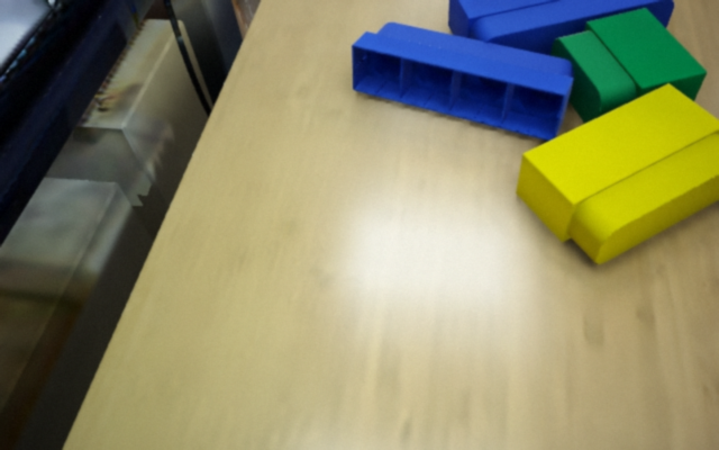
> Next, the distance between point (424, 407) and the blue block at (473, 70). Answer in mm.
That's roughly 185mm.
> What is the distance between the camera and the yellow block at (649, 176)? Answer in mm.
292mm.
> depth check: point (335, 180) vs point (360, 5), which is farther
Point (360, 5) sits farther back.
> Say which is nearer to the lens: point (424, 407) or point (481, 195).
Point (424, 407), it seems.
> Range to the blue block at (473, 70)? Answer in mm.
Approximately 342mm.
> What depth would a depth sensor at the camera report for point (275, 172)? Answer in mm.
The depth is 355mm.
